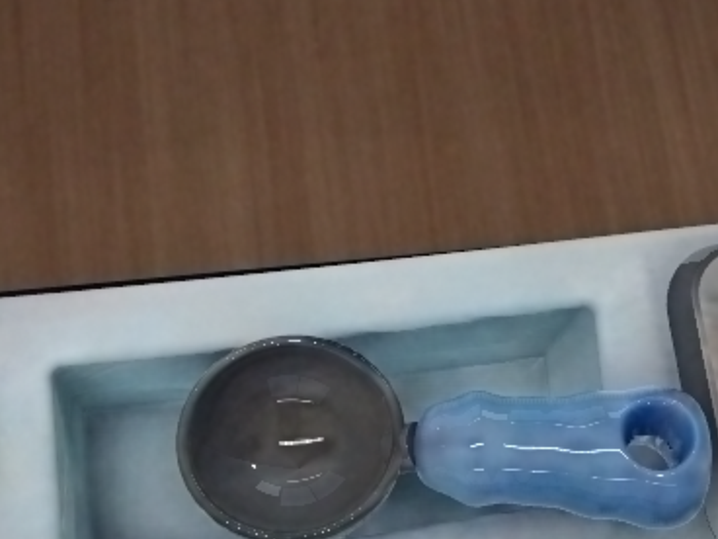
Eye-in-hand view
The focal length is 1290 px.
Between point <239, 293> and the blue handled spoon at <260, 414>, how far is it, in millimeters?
Approx. 22 mm
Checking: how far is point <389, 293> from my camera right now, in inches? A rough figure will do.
Approx. 9 in
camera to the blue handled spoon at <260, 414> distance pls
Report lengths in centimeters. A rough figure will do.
Approx. 23 cm
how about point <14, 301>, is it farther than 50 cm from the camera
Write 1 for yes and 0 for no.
0
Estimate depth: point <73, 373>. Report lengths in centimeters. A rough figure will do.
Approx. 22 cm
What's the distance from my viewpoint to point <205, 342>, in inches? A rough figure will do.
Approx. 9 in
